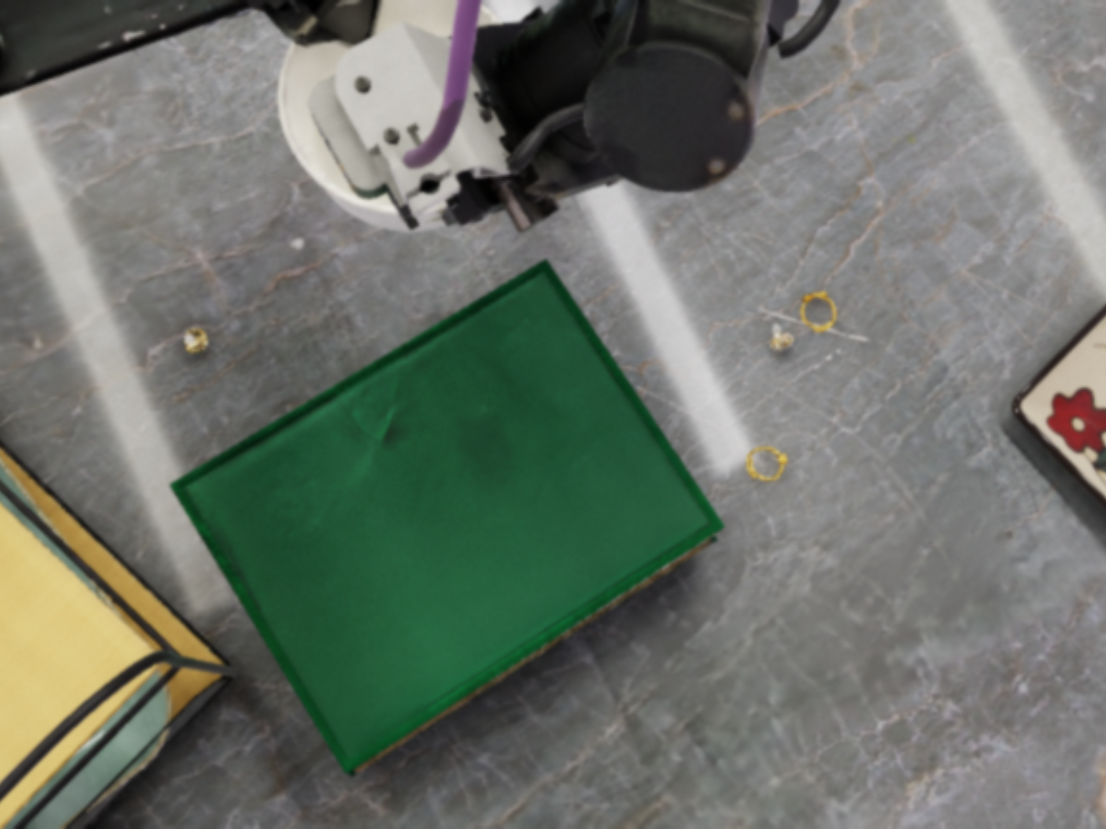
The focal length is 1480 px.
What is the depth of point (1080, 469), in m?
0.858
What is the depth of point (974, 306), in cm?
89.8
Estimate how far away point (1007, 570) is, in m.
0.866
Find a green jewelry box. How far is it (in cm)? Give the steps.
Pixel: (425, 497)
Edge pixels: (259, 631), (637, 395)
Size in pixels = √((637 − 259)² + (631 − 395)²) = 446 px
Physical size ≈ 22.8 cm
Distance = focal length × physical size ÷ size in pixels = 1480 × 22.8 ÷ 446 = 75.7 cm
